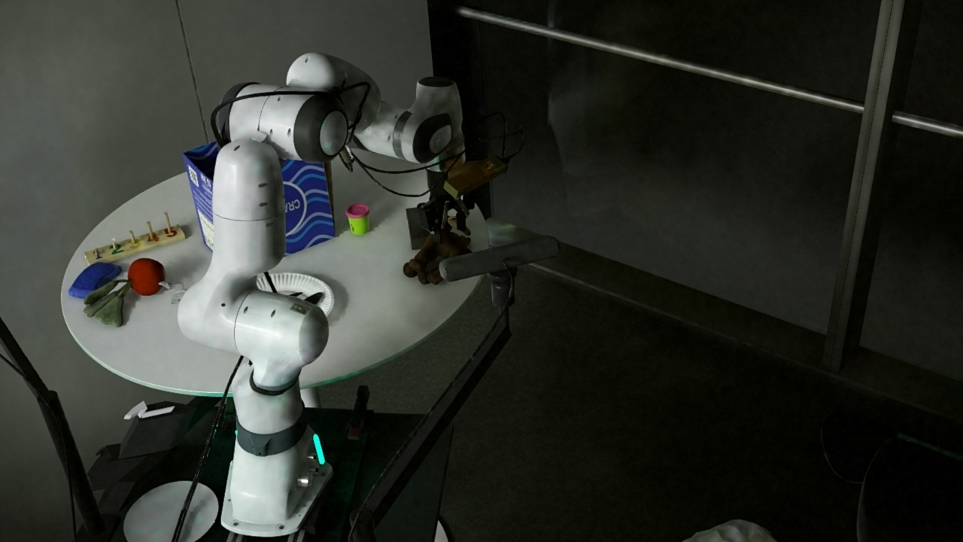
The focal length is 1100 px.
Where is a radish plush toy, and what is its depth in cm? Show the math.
Location: (101, 307)
Opposite edges: (94, 317), (163, 266)
Span in the image = sqrt((163 - 94)^2 + (317 - 266)^2) = 86 px
Physical span: about 17.2 cm
Depth = focal length * physical span / span in the image = 1100 * 17.2 / 86 = 220.0 cm
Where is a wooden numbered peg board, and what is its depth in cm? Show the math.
Location: (154, 240)
Opposite edges: (84, 255), (177, 224)
Span in the image = sqrt((177 - 84)^2 + (255 - 224)^2) = 98 px
Physical span: about 21.0 cm
Depth = focal length * physical span / span in the image = 1100 * 21.0 / 98 = 235.7 cm
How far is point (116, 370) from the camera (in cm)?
209.7
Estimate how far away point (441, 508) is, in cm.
319.2
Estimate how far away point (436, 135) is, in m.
2.05
